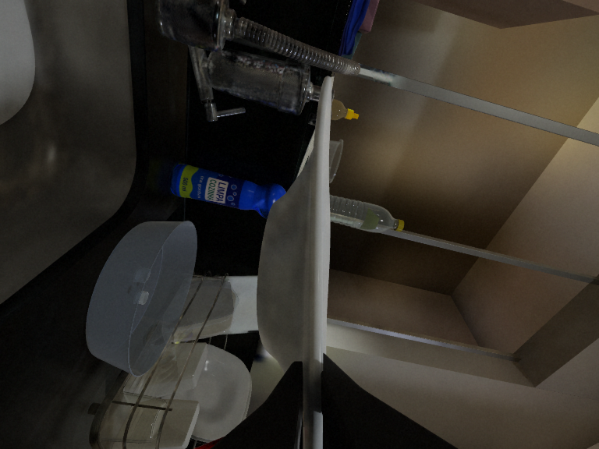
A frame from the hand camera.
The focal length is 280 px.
Who's farther from the camera here, the blue cleaner bottle seen at column 249, row 191 or the translucent plastic basin seen at column 140, row 286?
The blue cleaner bottle.
Could you work out the distance between the translucent plastic basin seen at column 140, row 286 and the white plate seen at column 298, row 281? A rough figure will do.
14 inches.
What's the camera's distance to the white plate seen at column 298, row 281? A rough figure will do.
5 inches.
What's the camera depth reading for the clear plastic bottle seen at column 377, row 222? A rough figure will do.
27 inches.
Depth-wise, which is further back, the surface at column 292, row 372 or the drying rack seen at column 95, row 432?
The drying rack seen at column 95, row 432.
how far is it the blue cleaner bottle seen at column 249, row 191 to the drying rack seen at column 95, row 432
A rough figure will do.
18 inches.
What's the camera depth reading for the surface at column 257, row 99? A rough figure will do.
16 inches.
